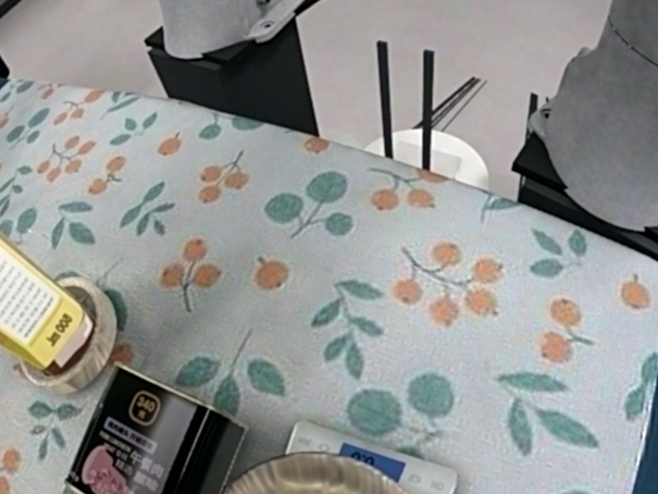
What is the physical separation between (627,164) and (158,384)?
344 millimetres

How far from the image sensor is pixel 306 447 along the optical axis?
0.900 feet

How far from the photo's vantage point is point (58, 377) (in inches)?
12.69

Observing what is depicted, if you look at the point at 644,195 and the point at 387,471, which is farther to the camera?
the point at 644,195

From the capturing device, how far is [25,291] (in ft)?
0.89

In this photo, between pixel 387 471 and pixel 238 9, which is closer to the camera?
pixel 387 471

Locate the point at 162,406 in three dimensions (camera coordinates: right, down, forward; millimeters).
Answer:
(-98, 87, 258)

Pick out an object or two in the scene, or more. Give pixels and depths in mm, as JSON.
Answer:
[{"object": "yellow bottle", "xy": [47, 313], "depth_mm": 294}, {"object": "black rectangular tin", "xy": [170, 471], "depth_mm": 236}]

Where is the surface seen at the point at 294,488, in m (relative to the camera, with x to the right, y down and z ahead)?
(-0.022, 0.127, 0.237)

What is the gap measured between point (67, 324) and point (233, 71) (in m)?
0.36

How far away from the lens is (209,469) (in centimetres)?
24.7

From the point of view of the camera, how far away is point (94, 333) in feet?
1.10

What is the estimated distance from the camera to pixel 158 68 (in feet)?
1.98

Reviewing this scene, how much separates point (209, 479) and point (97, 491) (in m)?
0.07

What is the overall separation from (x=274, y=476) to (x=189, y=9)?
487 mm

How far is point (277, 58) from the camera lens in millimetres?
602

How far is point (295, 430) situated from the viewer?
282mm
